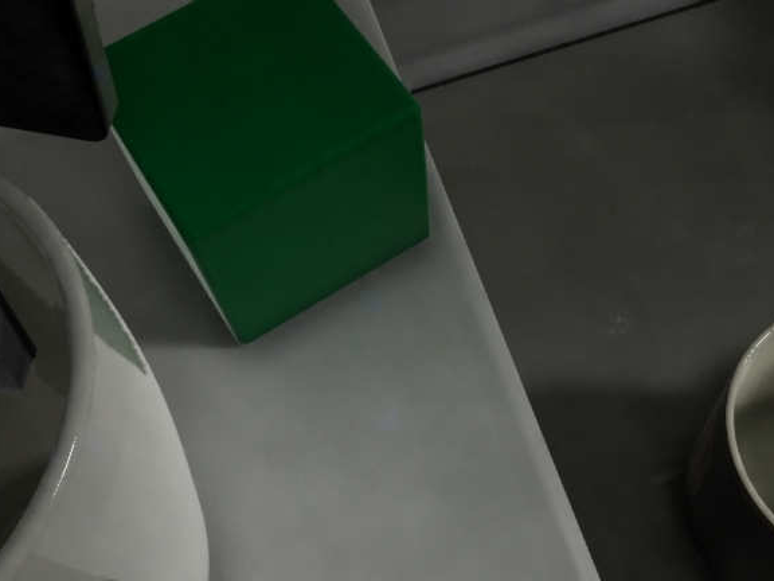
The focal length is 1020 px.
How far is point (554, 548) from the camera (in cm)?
19.9
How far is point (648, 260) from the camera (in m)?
0.44
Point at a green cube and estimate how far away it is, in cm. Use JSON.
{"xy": [208, 133], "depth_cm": 18.8}
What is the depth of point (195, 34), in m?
0.20
